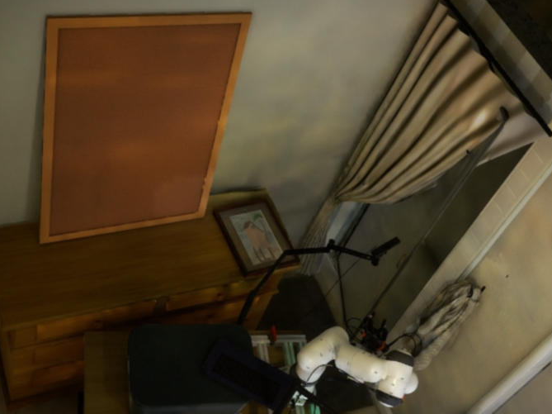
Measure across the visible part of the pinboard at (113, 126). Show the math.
Physical size ≈ 76.1 cm
Edges: (42, 124), (224, 130)
Size in the image = sqrt((224 - 42)^2 + (130 - 124)^2) = 182 px
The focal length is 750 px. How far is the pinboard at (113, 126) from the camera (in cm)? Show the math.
Distance from the camera = focal length * physical size / size in the image = 750 * 76.1 / 182 = 313.6 cm
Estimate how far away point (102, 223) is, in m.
3.330
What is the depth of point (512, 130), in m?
2.932
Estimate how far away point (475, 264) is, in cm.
334.2
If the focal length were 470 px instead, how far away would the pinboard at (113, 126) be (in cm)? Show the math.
Distance from the camera = focal length * physical size / size in the image = 470 * 76.1 / 182 = 196.5 cm
